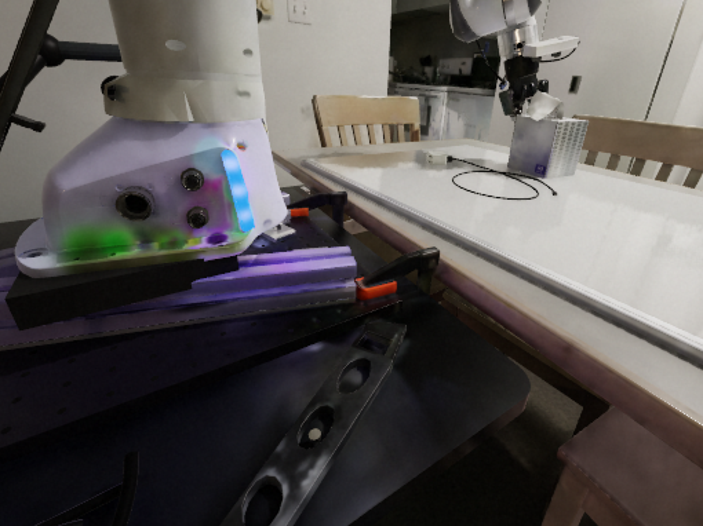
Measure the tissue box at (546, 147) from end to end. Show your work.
Physical size ≈ 13.5 cm
Edges: (541, 178), (552, 117)
Apparent size = √((552 - 541)² + (178 - 117)²) = 62 px
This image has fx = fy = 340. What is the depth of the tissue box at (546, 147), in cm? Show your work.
Depth = focal length × physical size / apparent size = 340 × 13.5 / 62 = 74.0 cm
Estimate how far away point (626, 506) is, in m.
0.457
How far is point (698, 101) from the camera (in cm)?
186.6
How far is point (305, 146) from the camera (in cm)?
185.8
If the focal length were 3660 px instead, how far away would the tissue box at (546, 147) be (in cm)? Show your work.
Depth = focal length × physical size / apparent size = 3660 × 13.5 / 62 = 796.9 cm
